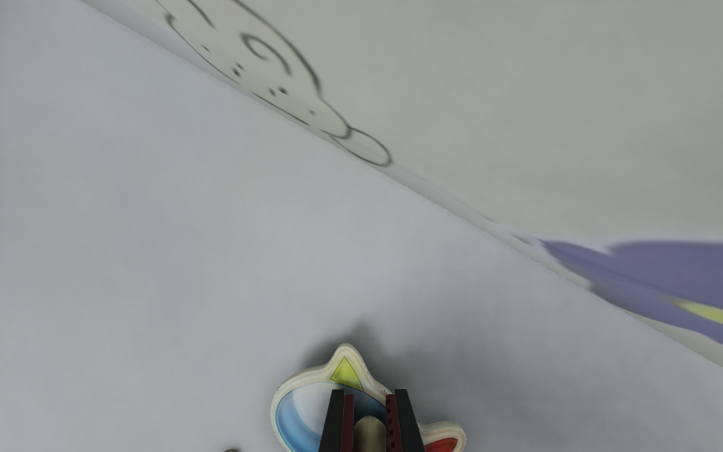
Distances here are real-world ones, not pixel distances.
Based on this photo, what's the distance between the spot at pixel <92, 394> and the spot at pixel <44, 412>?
23 mm
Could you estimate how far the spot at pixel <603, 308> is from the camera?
142 mm
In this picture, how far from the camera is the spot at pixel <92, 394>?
140 mm
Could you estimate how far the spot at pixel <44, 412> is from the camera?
140 mm
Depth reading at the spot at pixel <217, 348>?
142 mm
